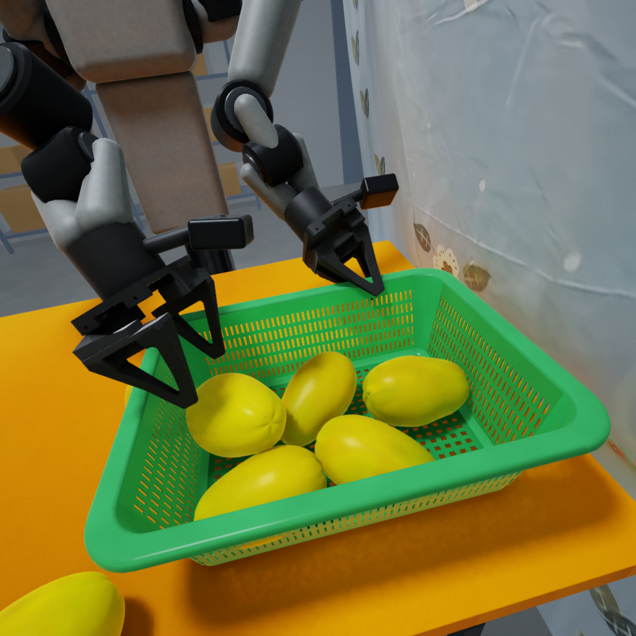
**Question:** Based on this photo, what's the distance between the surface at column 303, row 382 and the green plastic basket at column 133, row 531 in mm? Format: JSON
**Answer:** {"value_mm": 176}

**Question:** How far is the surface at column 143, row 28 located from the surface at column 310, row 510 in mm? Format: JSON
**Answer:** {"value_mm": 719}

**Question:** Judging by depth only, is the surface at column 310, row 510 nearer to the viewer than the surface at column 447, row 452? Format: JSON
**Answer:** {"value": true}

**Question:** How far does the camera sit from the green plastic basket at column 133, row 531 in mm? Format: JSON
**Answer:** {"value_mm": 222}

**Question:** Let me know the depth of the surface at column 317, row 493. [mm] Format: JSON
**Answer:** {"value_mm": 214}

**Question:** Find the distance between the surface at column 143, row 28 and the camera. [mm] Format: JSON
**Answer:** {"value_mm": 561}

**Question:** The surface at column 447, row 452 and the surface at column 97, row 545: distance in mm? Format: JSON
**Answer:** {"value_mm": 280}

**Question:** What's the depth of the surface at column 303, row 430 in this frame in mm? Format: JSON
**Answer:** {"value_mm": 334}

